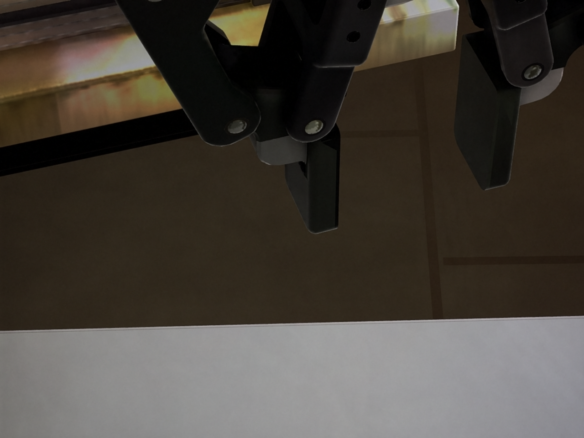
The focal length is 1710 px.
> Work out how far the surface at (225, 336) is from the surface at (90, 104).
16.0 cm
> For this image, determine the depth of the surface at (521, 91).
40.9 cm
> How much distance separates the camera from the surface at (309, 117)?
38.7 cm
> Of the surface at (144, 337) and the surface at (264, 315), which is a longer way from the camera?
the surface at (264, 315)
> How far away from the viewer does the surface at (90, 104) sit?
78.3 cm
